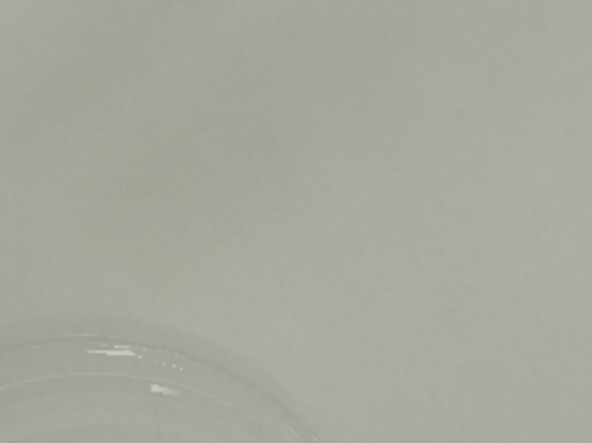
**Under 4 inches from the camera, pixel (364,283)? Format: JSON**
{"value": false}

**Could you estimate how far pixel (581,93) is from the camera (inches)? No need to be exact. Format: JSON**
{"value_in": 10}

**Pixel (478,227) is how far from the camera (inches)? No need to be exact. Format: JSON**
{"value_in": 9}

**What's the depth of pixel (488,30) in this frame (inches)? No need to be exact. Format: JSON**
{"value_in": 10}

